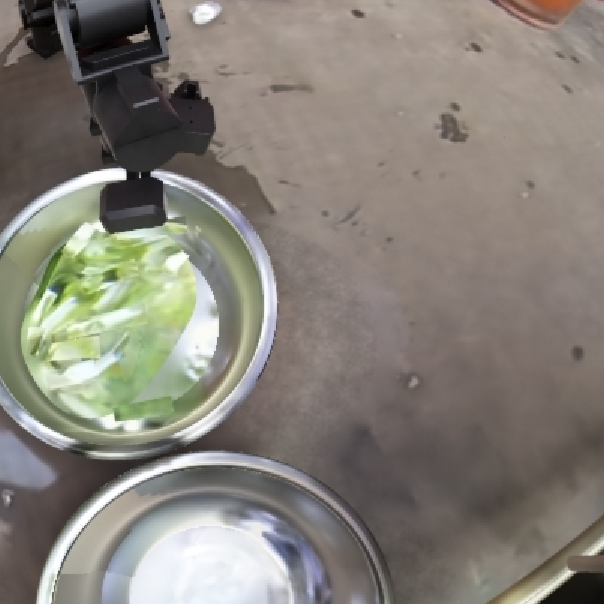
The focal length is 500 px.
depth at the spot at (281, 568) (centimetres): 52.7
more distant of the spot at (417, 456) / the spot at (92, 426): spot at (417, 456)
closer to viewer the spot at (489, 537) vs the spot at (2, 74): spot at (489, 537)
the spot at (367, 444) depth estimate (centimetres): 61.9
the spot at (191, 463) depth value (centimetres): 43.8
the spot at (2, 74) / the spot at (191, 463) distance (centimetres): 74.1
